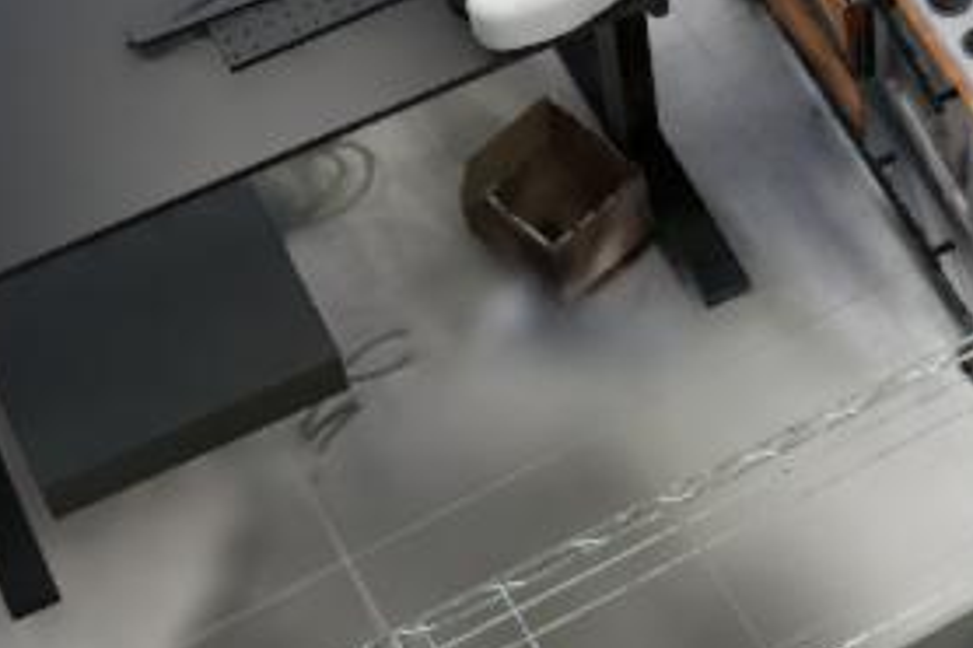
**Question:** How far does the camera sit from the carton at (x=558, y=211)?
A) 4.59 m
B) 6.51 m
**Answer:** A

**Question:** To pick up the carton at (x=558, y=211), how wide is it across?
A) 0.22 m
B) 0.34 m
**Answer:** A

